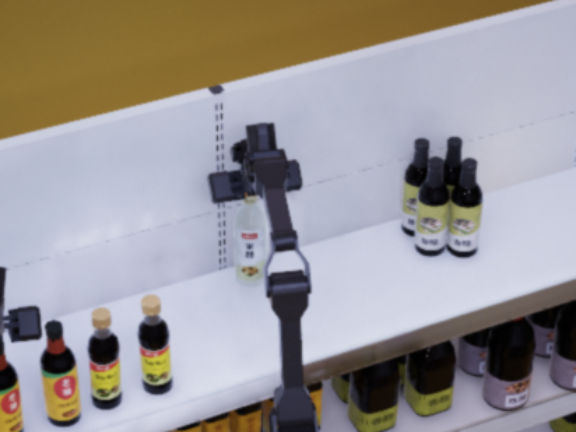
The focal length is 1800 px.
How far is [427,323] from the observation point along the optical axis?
377.6cm

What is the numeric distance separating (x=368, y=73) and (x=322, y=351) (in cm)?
58.7

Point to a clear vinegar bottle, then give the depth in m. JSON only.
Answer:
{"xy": [252, 267], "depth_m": 3.761}

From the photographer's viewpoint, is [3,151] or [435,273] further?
[435,273]

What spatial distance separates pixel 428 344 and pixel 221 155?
0.590m

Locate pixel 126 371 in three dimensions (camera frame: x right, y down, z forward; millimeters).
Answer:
(-328, 316, 3659)

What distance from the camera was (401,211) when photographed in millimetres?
3979

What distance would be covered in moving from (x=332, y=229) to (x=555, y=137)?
571mm

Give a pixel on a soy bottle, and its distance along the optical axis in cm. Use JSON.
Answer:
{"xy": [153, 375], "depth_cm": 356.3}

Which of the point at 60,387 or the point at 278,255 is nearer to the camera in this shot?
the point at 60,387

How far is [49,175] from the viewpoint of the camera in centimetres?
355.1

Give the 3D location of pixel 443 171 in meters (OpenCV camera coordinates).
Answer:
(0.339, -0.097, 3.897)

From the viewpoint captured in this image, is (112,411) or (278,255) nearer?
(112,411)

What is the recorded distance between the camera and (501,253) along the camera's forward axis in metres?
3.951

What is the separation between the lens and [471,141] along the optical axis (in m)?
3.996

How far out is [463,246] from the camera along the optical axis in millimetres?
3911

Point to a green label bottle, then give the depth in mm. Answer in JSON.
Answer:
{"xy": [434, 200], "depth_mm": 3837}

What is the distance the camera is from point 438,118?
12.824 feet

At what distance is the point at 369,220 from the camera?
4006 mm

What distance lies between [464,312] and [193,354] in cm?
58.5
